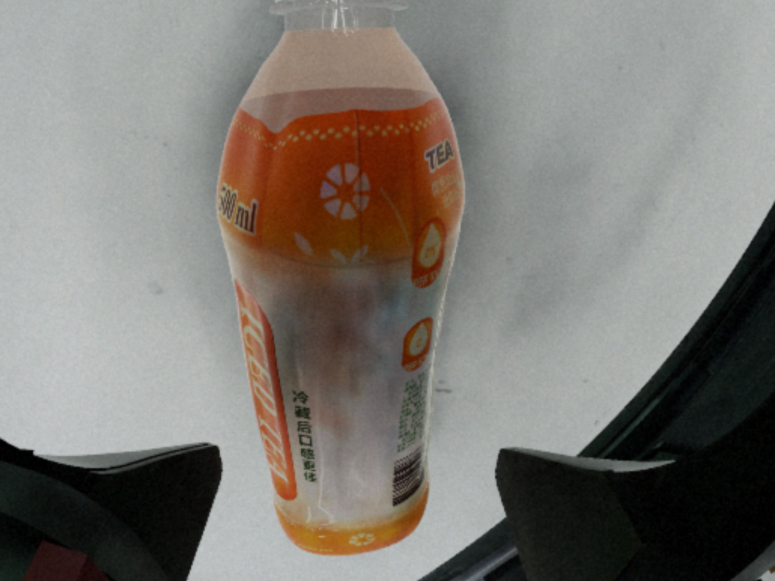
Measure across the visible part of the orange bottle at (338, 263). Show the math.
Physical span: about 5.3 cm
Edges: (228, 263), (452, 263)
Span in the image = 452 - 228 = 224 px
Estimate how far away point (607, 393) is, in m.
0.200
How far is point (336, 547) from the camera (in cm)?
14.9
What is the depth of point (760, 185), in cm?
14.6
